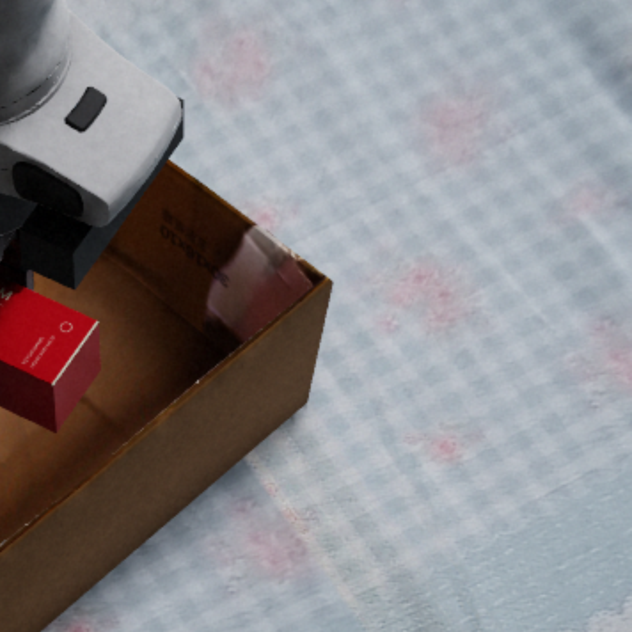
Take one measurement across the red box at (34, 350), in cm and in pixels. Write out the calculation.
Actual size ≈ 5.4 cm
Opposite edges: (7, 409), (57, 302)
Apparent size = √((57 − 7)² + (409 − 302)²) = 118 px
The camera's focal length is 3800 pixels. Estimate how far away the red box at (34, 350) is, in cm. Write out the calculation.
Depth = focal length × actual size / apparent size = 3800 × 5.4 / 118 = 173.9 cm
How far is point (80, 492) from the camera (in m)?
1.688
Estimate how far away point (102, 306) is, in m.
1.854
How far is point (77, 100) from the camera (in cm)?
151.7
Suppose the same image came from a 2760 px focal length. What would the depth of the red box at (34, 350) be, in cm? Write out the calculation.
Depth = focal length × actual size / apparent size = 2760 × 5.4 / 118 = 126.3 cm
